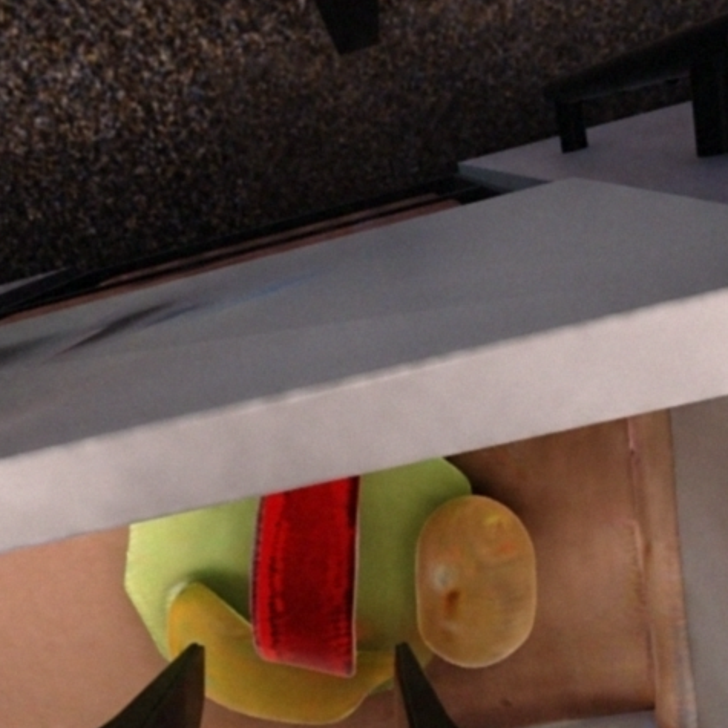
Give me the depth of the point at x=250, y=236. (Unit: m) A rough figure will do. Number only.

0.57

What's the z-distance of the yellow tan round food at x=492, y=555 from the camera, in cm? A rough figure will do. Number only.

14

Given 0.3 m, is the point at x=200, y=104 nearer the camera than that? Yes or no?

No.

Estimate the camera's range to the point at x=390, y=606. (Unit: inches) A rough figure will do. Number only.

7

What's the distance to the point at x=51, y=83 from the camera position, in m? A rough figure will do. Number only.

0.55

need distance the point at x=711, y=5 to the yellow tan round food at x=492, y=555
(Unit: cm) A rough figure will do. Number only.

56

